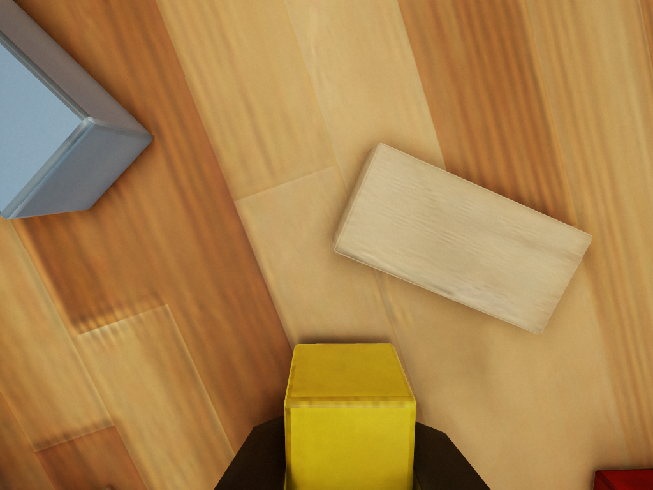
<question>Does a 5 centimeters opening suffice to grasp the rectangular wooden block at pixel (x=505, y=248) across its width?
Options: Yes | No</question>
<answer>Yes</answer>
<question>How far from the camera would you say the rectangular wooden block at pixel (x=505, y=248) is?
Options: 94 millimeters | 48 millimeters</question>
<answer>94 millimeters</answer>
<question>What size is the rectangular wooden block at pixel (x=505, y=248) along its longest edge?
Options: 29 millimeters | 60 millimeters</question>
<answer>60 millimeters</answer>
